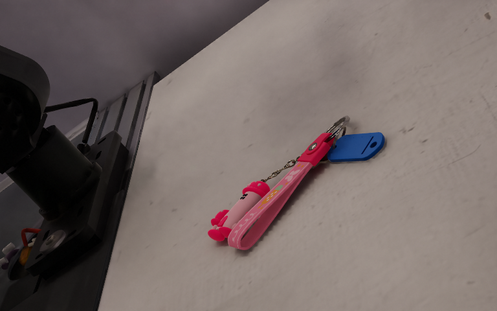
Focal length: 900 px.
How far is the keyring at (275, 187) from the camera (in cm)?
64.4
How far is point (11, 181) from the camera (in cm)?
114.0
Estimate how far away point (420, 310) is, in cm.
42.6
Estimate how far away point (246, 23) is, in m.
1.01
